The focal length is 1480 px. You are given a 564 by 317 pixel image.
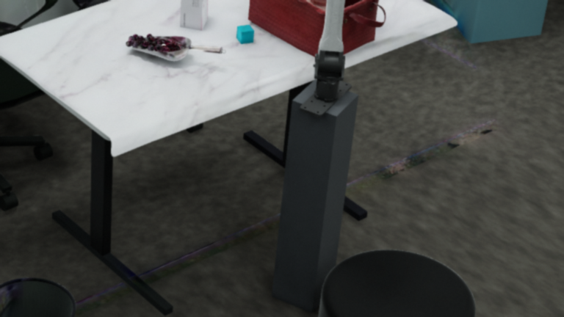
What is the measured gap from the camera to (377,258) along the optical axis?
14.508ft

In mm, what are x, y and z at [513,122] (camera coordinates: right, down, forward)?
(862, -135, 5521)

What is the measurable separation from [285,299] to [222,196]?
0.57 metres

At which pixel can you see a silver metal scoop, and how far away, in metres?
(167, 56), 4.234 metres

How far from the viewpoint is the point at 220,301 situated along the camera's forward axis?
452.9 cm

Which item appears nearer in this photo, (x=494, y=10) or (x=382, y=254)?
(x=382, y=254)

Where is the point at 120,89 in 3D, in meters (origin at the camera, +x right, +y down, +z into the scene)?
(-0.449, -0.193, 4.133)

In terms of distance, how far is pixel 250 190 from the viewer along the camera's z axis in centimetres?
502.2

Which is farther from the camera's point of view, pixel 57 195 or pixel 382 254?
pixel 57 195

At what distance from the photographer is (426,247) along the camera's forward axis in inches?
190.64

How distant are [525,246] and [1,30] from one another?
187.3cm

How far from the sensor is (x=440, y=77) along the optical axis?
574.4cm

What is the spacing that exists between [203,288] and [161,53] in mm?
787

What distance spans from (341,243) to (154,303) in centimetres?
69.3

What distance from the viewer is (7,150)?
5.10 metres

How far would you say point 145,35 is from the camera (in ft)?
14.39

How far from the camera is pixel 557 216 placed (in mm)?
5050

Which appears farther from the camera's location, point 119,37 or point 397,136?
point 397,136
